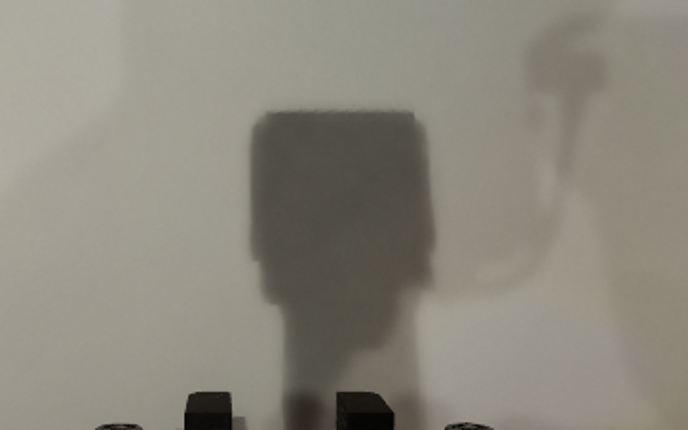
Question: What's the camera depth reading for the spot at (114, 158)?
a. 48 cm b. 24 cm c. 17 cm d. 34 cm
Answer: b. 24 cm

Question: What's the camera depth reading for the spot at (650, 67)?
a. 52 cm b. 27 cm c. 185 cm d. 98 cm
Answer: b. 27 cm

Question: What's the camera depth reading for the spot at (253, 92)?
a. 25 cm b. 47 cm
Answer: a. 25 cm

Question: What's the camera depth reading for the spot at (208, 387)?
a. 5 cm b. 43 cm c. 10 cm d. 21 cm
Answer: d. 21 cm

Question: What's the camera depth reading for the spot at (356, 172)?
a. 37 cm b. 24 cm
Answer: b. 24 cm

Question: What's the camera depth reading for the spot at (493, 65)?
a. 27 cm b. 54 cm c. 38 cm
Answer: a. 27 cm

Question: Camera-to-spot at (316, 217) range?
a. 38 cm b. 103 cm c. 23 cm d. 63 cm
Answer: c. 23 cm

